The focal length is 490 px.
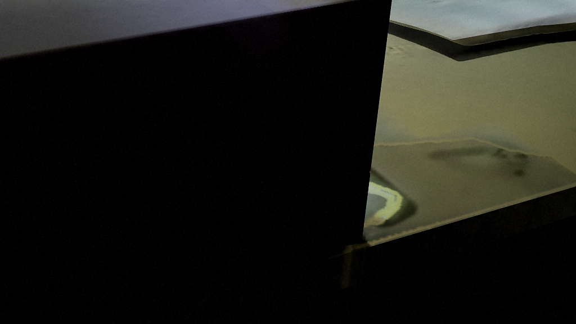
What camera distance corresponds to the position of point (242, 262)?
0.724 feet

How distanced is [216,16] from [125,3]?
0.110 feet

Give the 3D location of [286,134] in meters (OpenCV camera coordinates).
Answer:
(-0.001, -0.010, 0.180)

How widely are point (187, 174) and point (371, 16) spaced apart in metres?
0.084

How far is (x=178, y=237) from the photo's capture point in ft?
0.660

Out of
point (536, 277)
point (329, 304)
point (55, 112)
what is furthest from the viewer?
point (536, 277)

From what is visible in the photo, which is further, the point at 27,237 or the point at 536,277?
the point at 536,277

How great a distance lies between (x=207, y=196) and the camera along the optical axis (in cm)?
17.8

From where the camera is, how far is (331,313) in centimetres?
26.9

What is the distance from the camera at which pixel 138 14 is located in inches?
5.93

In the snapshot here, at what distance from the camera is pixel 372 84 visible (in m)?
0.188

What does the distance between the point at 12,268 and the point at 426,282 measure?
21.7 cm

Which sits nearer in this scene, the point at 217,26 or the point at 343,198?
the point at 217,26

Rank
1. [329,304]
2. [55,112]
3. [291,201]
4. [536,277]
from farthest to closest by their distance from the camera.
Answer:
[536,277]
[329,304]
[291,201]
[55,112]

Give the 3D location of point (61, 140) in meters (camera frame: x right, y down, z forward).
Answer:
(-0.065, -0.006, 0.141)

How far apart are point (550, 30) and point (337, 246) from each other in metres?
0.358

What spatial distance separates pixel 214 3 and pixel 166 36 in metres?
0.028

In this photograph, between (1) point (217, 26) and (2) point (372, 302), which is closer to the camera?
(1) point (217, 26)

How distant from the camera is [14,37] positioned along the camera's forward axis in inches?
5.32

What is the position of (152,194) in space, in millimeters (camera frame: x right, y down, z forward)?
(-46, 11, 166)

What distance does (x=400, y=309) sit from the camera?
29.4cm

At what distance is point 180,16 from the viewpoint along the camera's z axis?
15.0 cm
